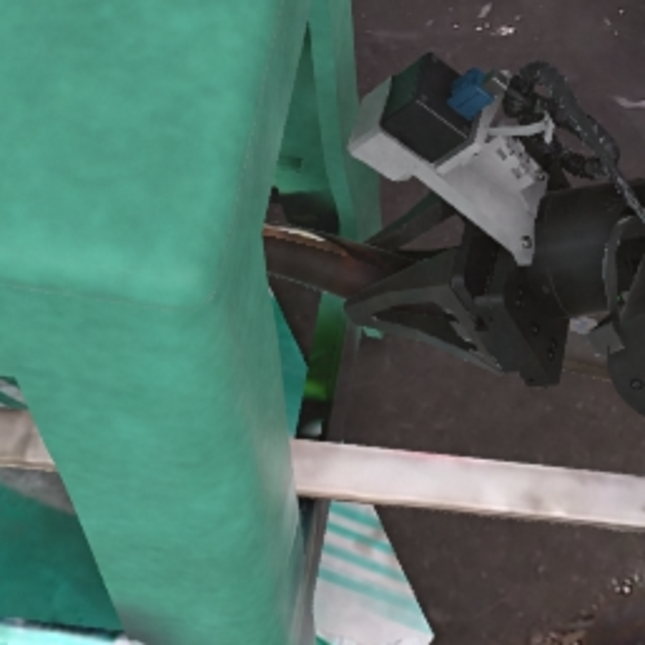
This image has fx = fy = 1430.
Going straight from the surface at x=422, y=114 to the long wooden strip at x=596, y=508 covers 22.7 cm.
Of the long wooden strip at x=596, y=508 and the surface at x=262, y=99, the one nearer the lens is the surface at x=262, y=99.
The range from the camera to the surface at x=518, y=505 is 67.8 cm.
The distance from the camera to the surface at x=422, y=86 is 56.1 cm.
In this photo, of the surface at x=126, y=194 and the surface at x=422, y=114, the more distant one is the surface at x=422, y=114.
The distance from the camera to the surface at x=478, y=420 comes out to 85.8 cm.
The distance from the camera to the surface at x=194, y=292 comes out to 39.4 cm.
